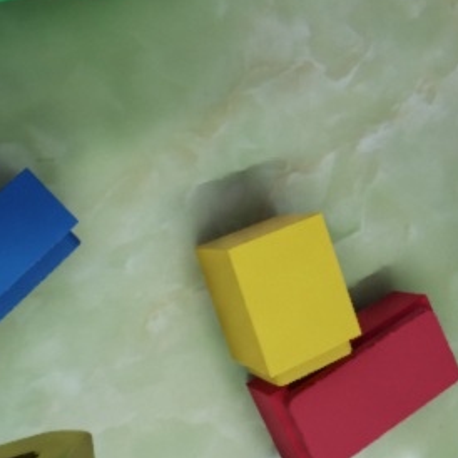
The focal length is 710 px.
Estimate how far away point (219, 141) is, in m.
0.23
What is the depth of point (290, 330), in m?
0.20
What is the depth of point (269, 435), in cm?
23.3
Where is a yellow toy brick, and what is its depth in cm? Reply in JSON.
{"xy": [259, 318], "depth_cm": 20.0}
